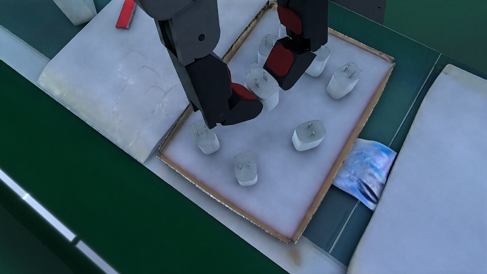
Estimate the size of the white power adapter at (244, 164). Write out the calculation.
Actual size ≈ 5.0 cm
Edges: (243, 152), (247, 185)
Size in the image = √((247 - 243)² + (185 - 152)²) = 33 px
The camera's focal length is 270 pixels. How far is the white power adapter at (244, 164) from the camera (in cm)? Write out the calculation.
Depth = focal length × actual size / size in the image = 270 × 5.0 / 33 = 40.9 cm
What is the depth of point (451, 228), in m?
0.38
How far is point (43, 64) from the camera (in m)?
0.52
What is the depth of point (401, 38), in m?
0.49
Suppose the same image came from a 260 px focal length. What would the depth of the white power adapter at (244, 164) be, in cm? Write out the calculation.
Depth = focal length × actual size / size in the image = 260 × 5.0 / 33 = 39.4 cm
